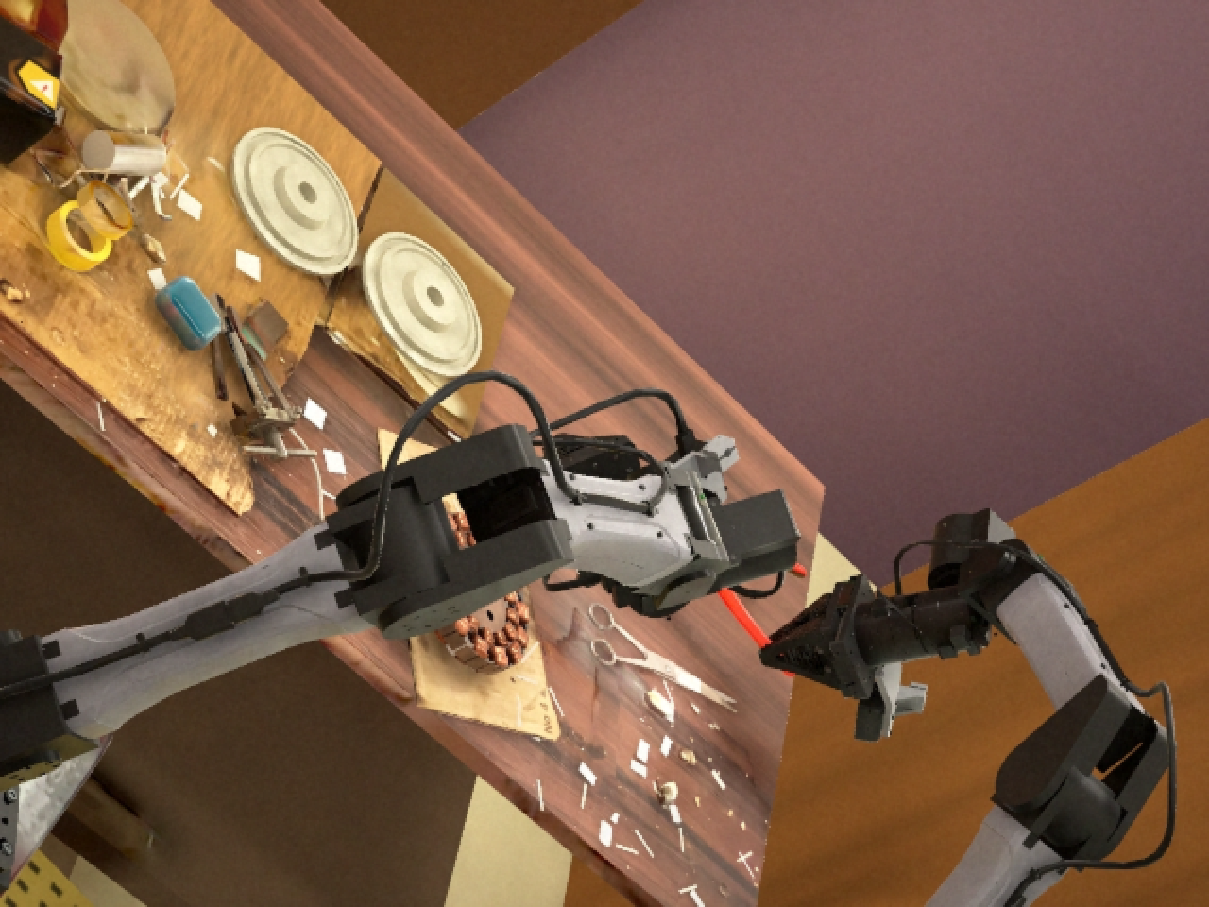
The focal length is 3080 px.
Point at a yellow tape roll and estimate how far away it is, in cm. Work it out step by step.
Location: (57, 235)
Edges: (53, 211), (98, 264)
Size in the image = sqrt((98 - 53)**2 + (264 - 211)**2) = 70 px
True size ~ 5.1 cm
Depth = focal length * true size / size in the image = 3080 * 5.1 / 70 = 224.4 cm
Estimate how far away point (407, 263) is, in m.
2.608
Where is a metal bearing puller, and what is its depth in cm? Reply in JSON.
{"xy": [265, 424], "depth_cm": 236.2}
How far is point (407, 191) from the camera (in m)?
2.674
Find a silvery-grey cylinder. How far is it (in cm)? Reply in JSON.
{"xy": [114, 150], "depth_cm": 234.4}
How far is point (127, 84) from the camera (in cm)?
243.1
